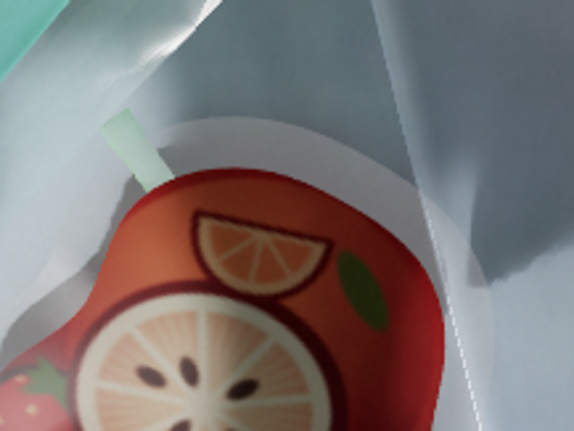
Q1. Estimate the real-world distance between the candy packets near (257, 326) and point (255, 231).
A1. 1.3 cm

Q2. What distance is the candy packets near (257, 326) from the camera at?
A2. 20.9 cm

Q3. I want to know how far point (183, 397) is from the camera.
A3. 21.1 cm

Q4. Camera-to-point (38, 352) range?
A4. 20.9 cm

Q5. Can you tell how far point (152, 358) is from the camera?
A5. 20.9 cm

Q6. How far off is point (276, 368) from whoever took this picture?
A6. 21.0 cm

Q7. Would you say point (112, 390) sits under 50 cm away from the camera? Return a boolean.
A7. True

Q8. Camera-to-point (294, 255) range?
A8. 20.6 cm

